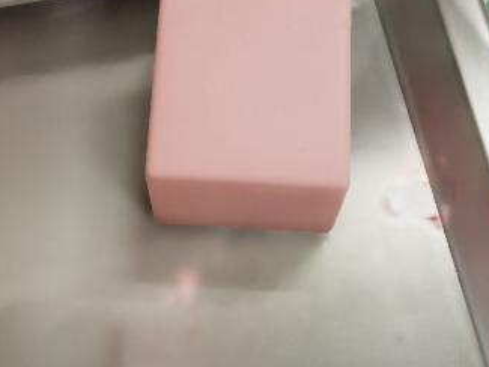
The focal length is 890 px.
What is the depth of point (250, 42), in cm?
40.6
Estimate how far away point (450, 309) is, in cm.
43.3
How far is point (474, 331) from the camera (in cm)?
42.9
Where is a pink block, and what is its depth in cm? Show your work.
Pixel: (233, 95)
Endpoints: (152, 99), (350, 109)
Span in the image = √((350 - 152)² + (109 - 99)²) = 198 px
Real span ≈ 8.8 cm
Depth = focal length × real span / span in the image = 890 × 8.8 / 198 = 39.6 cm
